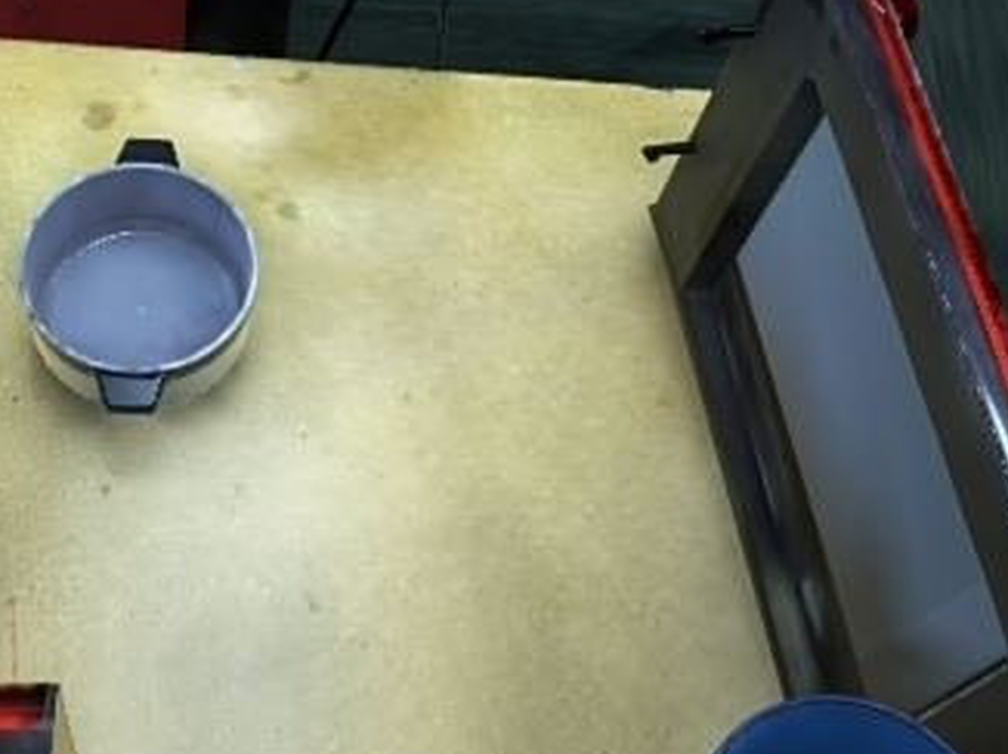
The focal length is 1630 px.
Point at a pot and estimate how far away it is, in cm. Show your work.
Position in the image: (146, 307)
Endpoints: (52, 197), (225, 370)
Size in pixels = √((225 - 52)² + (370 - 197)²) = 245 px
Actual size ≈ 13.0 cm
Depth = focal length · actual size / size in pixels = 1630 · 13.0 / 245 = 86.5 cm
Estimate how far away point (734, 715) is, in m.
0.844
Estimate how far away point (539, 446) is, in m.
0.899
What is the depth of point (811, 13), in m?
0.725
